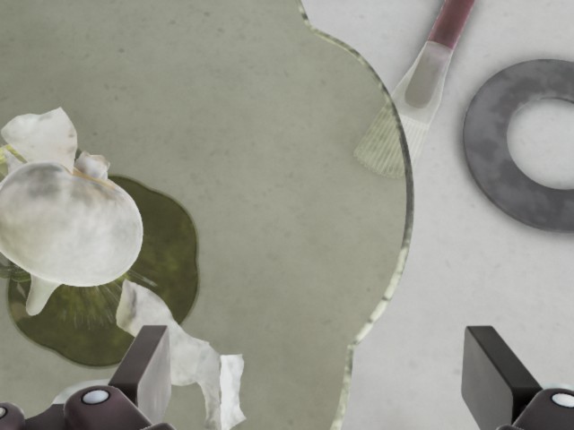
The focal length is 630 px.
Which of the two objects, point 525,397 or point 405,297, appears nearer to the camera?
point 525,397

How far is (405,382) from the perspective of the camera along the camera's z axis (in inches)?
13.56

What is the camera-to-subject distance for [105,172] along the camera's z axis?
22.5cm

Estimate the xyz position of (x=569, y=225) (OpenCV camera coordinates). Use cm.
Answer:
(16.3, 0.6, 36.6)

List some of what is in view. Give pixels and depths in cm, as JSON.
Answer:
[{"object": "garlic skin", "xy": [148, 305], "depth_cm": 23.9}, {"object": "white garlic bulb", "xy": [49, 194], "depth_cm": 20.3}]

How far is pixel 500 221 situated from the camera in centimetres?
37.3

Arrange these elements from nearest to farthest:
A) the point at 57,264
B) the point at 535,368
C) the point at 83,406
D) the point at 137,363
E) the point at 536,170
the point at 83,406
the point at 137,363
the point at 57,264
the point at 535,368
the point at 536,170

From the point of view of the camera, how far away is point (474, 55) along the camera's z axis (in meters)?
0.41

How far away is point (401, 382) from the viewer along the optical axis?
34.5cm

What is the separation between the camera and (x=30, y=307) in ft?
0.76

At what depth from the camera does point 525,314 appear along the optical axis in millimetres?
355

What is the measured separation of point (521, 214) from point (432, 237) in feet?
0.17

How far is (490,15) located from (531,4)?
0.03 meters

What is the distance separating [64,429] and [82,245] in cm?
8.9

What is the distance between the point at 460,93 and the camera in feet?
1.31

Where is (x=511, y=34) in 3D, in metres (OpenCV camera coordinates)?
(0.146, -0.118, 0.412)

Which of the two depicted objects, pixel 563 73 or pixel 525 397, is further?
pixel 563 73

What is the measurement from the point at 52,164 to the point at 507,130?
277 millimetres
